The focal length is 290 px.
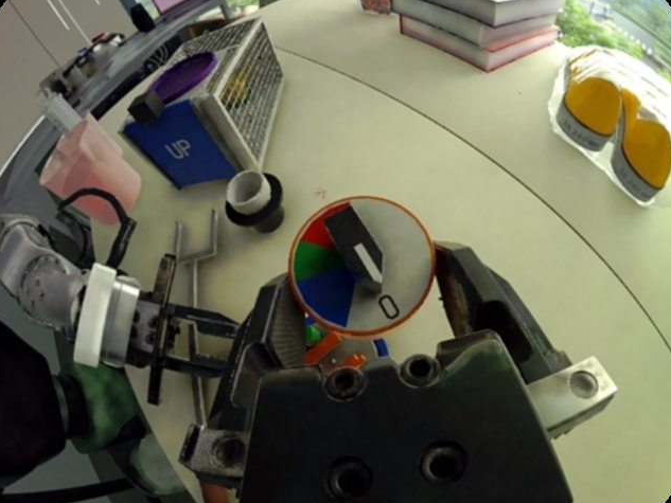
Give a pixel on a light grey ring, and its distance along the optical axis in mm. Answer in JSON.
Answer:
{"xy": [246, 197], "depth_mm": 226}

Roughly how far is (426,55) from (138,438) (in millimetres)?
684

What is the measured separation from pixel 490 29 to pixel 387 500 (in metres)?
0.412

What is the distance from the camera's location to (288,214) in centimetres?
24.2

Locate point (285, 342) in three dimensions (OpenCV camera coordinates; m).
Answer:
(-0.014, 0.026, 0.078)

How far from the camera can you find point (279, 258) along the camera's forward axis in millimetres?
227

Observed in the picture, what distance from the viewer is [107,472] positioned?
32.12 inches

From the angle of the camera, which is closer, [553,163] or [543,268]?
[543,268]

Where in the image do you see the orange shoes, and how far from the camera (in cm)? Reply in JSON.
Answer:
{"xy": [596, 90], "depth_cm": 16.0}

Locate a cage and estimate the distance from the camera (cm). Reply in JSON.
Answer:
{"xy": [197, 141], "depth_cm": 21.3}

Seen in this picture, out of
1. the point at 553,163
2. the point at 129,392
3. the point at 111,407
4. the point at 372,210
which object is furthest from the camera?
the point at 129,392

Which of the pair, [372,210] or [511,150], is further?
[511,150]

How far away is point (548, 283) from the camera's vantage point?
0.178m

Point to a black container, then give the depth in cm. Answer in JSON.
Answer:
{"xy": [261, 220], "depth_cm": 20.4}

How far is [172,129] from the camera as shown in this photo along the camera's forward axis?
197mm

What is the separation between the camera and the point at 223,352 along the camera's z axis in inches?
8.02

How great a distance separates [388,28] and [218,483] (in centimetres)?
53.4

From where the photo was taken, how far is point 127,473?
0.232m

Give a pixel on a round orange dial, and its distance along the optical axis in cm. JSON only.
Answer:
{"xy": [343, 275], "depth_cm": 9.3}

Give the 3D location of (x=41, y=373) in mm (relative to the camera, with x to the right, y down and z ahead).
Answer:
(-343, 142, 183)

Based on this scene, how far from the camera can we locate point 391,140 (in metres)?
0.257

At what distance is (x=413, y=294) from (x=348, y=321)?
2.2cm
